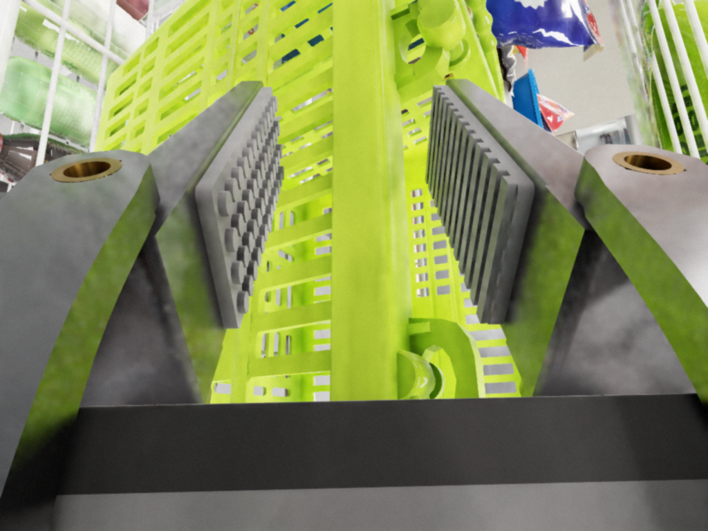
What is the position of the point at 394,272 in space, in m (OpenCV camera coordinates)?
(0.008, 0.001, 0.091)

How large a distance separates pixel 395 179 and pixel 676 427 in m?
0.08

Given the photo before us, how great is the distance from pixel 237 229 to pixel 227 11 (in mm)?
160

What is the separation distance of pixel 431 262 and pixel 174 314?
1.000 ft

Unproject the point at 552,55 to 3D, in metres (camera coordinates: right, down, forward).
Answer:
(0.726, -0.769, 1.650)

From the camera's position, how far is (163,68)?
0.672ft

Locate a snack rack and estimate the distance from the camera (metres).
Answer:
(10, 9), 0.209 metres

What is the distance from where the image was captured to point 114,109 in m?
0.23

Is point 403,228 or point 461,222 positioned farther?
point 403,228

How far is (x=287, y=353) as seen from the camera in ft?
1.16

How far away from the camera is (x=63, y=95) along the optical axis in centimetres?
44.4

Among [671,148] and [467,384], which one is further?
[671,148]

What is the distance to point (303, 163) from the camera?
0.13 meters

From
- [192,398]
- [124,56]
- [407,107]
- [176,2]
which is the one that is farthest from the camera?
[176,2]

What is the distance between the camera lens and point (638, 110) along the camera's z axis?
29.7 cm

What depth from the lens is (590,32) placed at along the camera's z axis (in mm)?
316

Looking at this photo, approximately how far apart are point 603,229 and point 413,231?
0.32 meters

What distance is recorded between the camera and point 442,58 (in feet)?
0.36
